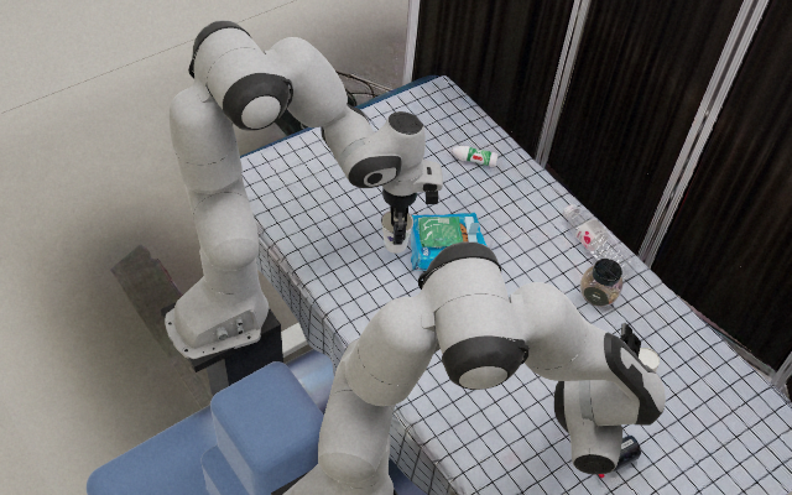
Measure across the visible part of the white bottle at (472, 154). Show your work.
Physical size ≈ 11.9 cm
Edge pixels: (451, 150), (497, 160)
Apparent size = √((497 - 451)² + (160 - 150)²) = 47 px
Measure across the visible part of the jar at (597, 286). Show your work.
Physical size ≈ 9.0 cm
Edge pixels: (580, 279), (618, 296)
Apparent size = √((618 - 580)² + (296 - 279)²) = 42 px
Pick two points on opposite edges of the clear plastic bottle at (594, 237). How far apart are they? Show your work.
Physical size ≈ 20.8 cm
Edge pixels: (571, 211), (629, 276)
Apparent size = √((629 - 571)² + (276 - 211)²) = 87 px
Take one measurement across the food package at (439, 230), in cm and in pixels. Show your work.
Physical size ≈ 9.5 cm
Edge pixels: (419, 232), (460, 229)
Apparent size = √((460 - 419)² + (232 - 229)²) = 41 px
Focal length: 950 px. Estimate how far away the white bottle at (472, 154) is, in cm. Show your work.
Distance = focal length · physical size / apparent size = 950 · 11.9 / 47 = 240.5 cm
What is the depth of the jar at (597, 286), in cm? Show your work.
Distance = focal length · physical size / apparent size = 950 · 9.0 / 42 = 203.6 cm
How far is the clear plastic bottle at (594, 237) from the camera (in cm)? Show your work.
Distance = focal length · physical size / apparent size = 950 · 20.8 / 87 = 227.1 cm
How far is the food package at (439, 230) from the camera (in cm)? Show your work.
Distance = focal length · physical size / apparent size = 950 · 9.5 / 41 = 220.1 cm
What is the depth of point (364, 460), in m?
1.486
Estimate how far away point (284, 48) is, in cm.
160.9
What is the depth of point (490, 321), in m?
1.296
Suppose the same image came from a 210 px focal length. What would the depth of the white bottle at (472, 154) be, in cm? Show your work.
Distance = focal length · physical size / apparent size = 210 · 11.9 / 47 = 53.2 cm
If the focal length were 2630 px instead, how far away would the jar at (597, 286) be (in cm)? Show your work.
Distance = focal length · physical size / apparent size = 2630 · 9.0 / 42 = 563.6 cm
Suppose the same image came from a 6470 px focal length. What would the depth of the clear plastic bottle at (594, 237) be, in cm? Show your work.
Distance = focal length · physical size / apparent size = 6470 · 20.8 / 87 = 1546.9 cm
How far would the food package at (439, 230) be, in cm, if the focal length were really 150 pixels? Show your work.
Distance = focal length · physical size / apparent size = 150 · 9.5 / 41 = 34.8 cm
